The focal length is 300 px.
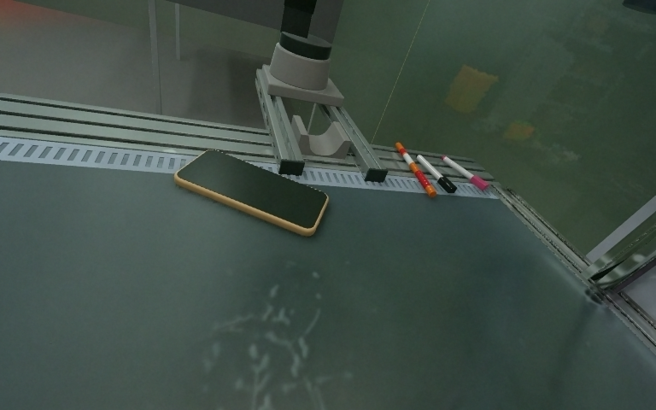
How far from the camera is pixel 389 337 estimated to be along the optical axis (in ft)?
0.809

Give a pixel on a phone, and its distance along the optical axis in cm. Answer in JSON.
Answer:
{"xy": [253, 199], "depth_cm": 31.2}

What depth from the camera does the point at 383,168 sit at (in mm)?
425

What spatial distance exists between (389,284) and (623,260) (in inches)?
12.17

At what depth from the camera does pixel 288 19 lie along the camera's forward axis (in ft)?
1.654

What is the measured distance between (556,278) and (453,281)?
0.162m

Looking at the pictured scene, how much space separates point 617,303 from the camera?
371mm

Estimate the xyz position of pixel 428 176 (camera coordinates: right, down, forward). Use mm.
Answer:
(162, -46, 491)

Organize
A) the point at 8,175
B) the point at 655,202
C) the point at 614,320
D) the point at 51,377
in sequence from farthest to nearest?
the point at 655,202
the point at 614,320
the point at 8,175
the point at 51,377

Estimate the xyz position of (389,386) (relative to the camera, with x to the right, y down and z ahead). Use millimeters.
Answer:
(44, 130, 217)

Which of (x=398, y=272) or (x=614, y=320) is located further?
(x=614, y=320)

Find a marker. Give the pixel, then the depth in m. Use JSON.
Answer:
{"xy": [445, 182], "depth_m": 0.466}

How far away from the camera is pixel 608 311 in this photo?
354 mm

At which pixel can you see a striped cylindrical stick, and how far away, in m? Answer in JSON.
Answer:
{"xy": [401, 149], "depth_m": 0.519}

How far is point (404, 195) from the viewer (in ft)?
1.391

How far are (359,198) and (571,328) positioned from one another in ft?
0.864

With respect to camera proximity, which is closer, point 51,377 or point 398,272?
point 51,377

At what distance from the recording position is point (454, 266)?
33.8cm

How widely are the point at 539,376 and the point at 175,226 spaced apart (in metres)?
0.342

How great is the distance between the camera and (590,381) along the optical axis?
0.270m
